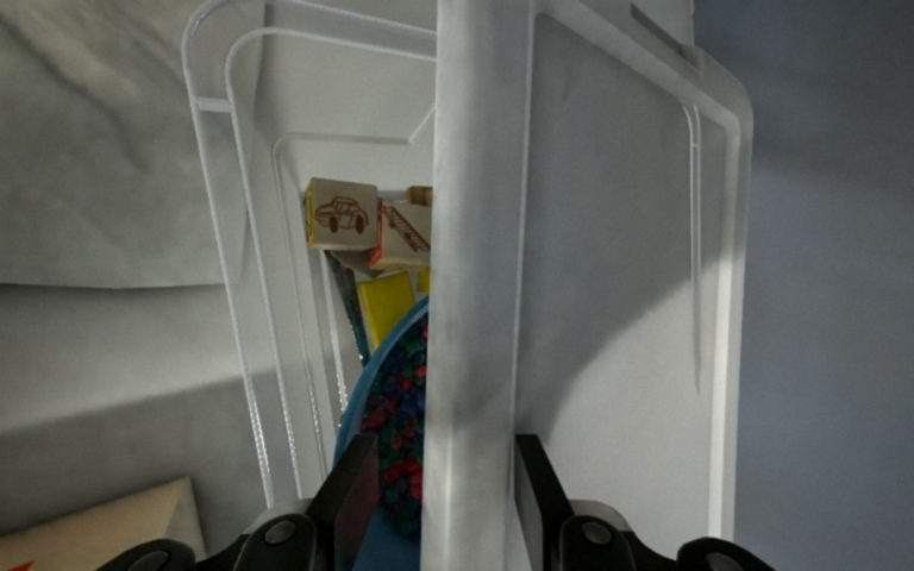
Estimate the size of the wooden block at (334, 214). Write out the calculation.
Actual size: about 3.7 cm
Endpoints: (304, 214), (378, 214)
Apparent size = 378 - 304 = 74 px
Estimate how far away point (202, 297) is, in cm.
16.3
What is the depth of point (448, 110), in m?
0.088
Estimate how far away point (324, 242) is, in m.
0.148
